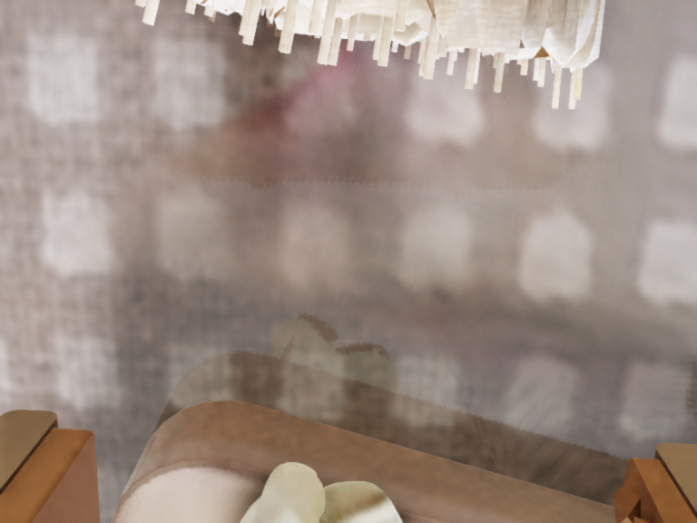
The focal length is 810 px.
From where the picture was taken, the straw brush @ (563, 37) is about 7.3 cm away.
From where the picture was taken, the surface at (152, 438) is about 13.8 cm away.
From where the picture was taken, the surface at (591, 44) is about 8.0 cm away.
